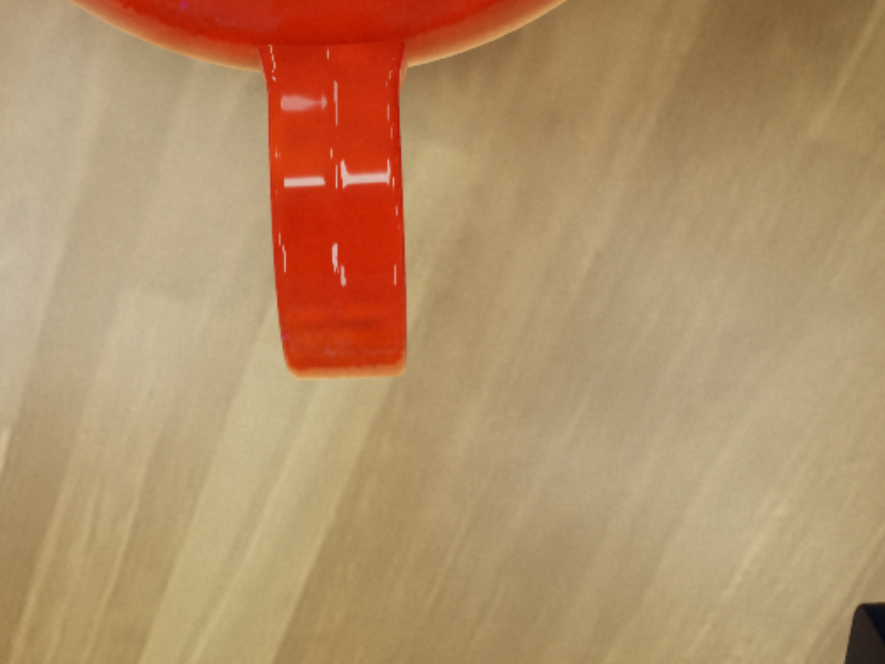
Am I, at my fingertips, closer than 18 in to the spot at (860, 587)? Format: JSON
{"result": true}
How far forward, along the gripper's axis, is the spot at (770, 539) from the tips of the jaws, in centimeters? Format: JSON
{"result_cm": 12.0}
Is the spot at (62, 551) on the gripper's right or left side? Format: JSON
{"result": "left"}
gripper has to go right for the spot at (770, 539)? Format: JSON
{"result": true}
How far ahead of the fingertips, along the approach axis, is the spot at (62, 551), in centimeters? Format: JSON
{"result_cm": 12.0}
